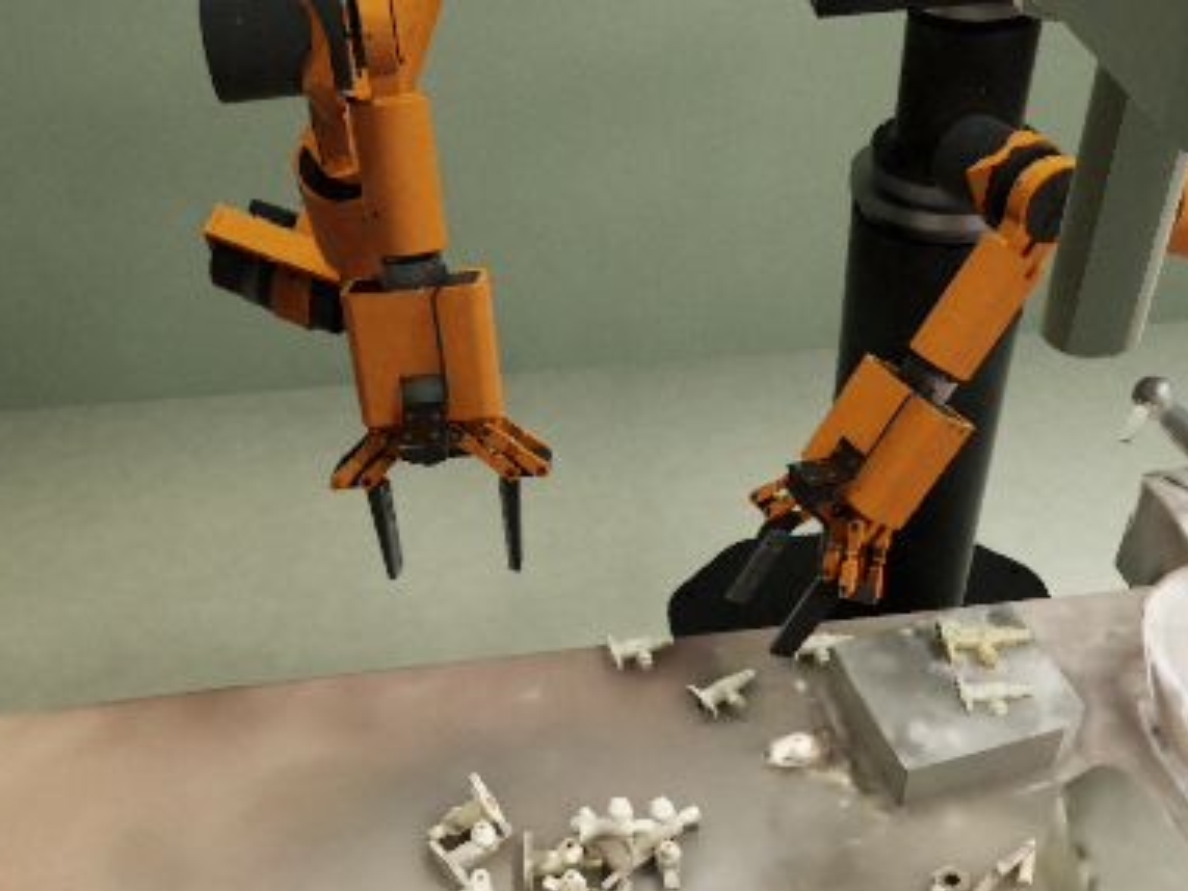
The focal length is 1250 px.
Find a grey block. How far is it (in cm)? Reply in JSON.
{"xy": [868, 674], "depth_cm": 88.1}
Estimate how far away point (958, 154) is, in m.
0.793
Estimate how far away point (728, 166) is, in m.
2.398
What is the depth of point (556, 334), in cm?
264.3
